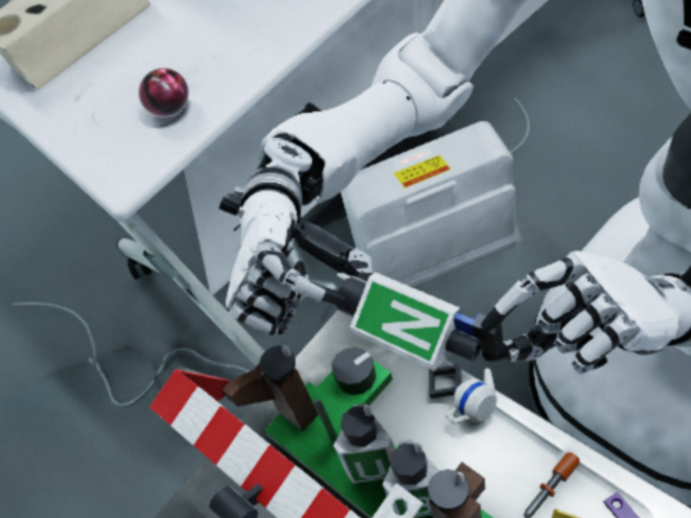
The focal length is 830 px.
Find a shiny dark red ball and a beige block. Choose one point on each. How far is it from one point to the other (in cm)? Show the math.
Shiny dark red ball: pixel (152, 93), depth ≈ 116.6 cm
Beige block: pixel (55, 10), depth ≈ 125.9 cm
Offset across the image ≈ 22.8 cm
Depth offset = 125.9 − 116.6 = 9.3 cm
Distance = √(offset across the image² + depth offset²) = √(22.8² + 9.3²) = 24.6 cm
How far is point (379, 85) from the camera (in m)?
0.951
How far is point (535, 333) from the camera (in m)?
0.648
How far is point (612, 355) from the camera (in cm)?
133.6
